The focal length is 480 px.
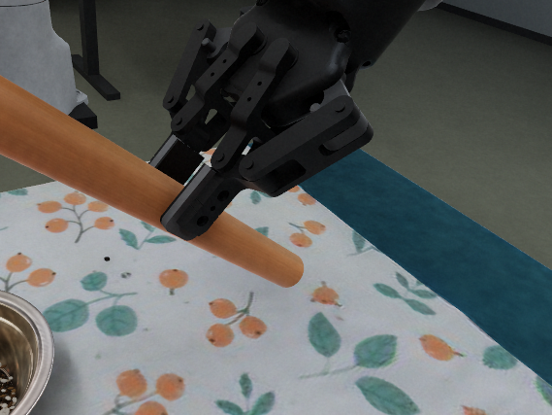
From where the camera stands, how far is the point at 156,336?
1.204ft

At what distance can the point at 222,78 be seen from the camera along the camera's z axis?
9.66 inches

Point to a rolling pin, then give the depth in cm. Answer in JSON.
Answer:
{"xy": [63, 142], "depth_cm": 18.9}

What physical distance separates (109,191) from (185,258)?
0.782 feet

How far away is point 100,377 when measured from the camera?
0.33 metres

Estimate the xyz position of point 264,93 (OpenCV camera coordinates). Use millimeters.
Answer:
(-5, -53, 224)

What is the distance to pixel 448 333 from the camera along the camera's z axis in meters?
0.41

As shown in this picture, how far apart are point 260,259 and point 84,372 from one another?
149 mm

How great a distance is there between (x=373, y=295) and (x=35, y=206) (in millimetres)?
337

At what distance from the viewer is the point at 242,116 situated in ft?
0.74

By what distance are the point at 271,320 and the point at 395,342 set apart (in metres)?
0.10

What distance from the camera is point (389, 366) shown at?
1.237 feet

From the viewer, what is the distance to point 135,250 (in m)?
0.44

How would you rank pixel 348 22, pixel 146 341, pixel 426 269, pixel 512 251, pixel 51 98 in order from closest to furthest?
pixel 348 22 → pixel 146 341 → pixel 426 269 → pixel 512 251 → pixel 51 98

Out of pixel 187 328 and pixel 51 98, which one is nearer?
pixel 187 328

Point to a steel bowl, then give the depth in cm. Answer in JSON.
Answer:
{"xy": [9, 330], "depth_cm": 31.6}

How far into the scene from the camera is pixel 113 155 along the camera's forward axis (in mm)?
209

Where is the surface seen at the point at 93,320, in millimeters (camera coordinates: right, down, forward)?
(-140, 86, 370)

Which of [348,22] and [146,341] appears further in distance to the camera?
[146,341]
